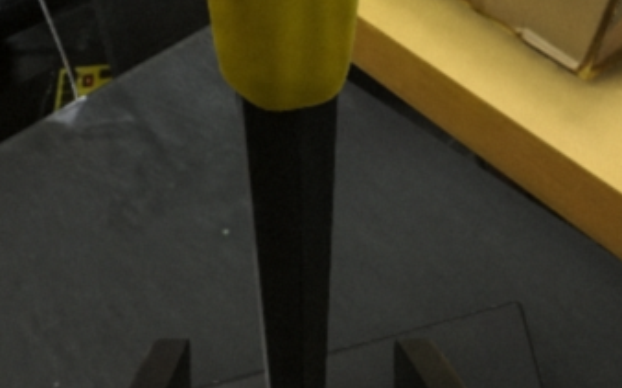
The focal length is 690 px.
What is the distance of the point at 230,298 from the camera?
233mm

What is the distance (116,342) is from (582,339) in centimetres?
14.7

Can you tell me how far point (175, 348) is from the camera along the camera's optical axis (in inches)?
4.90

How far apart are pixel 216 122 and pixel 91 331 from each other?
0.098 meters

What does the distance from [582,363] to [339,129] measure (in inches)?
4.74

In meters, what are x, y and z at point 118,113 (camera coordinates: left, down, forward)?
(0.081, -0.034, 0.284)

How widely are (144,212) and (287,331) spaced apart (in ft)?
0.544

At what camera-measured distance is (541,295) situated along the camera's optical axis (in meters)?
0.236

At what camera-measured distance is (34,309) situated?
9.02 inches

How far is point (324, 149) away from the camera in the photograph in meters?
0.071

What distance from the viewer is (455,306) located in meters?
0.233

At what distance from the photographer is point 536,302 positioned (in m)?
0.234

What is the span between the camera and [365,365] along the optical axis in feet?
0.562

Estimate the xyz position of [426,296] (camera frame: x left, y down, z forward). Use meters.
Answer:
(-0.038, 0.033, 0.235)

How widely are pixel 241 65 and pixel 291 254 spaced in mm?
30

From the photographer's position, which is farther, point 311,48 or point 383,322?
point 383,322

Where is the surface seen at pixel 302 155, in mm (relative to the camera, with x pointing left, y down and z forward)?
(1, -4, 69)

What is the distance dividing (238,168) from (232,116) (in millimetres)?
28

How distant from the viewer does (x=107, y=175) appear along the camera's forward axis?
10.39 inches
